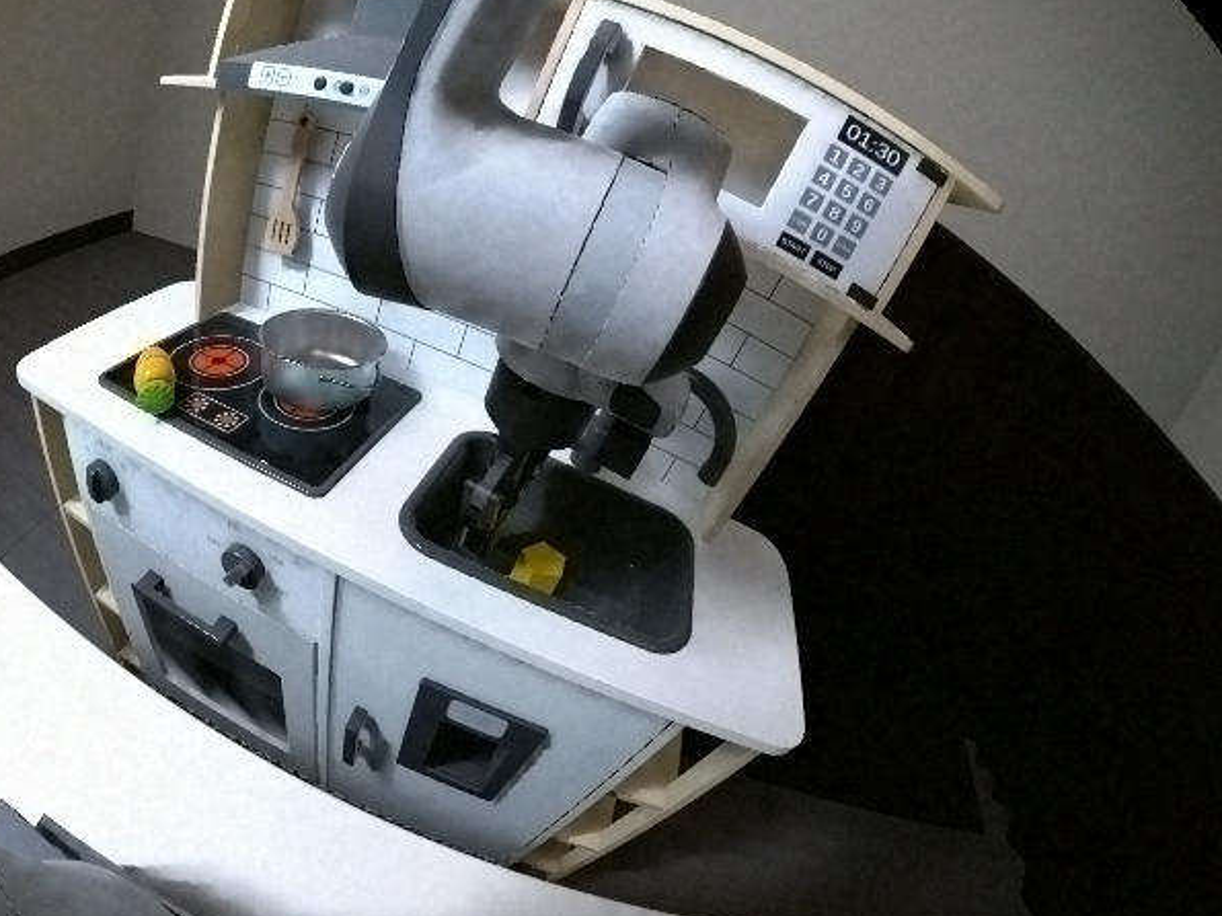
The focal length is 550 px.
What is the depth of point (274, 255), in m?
0.508
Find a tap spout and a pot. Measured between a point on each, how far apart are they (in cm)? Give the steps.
Tap spout: pixel (723, 413), depth ≈ 44.7 cm
Pot: pixel (344, 354), depth ≈ 51.4 cm
Offset in the image plane ≈ 36.5 cm
Depth offset = 51.4 - 44.7 = 6.7 cm
Total distance = √(offset in the image plane² + depth offset²) = √(36.5² + 6.7²) = 37.1 cm
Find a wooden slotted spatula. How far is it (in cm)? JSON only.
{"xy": [276, 241], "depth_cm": 47.5}
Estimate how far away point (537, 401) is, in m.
0.335
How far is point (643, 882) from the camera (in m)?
0.764
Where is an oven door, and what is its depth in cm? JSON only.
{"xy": [226, 662], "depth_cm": 53.3}
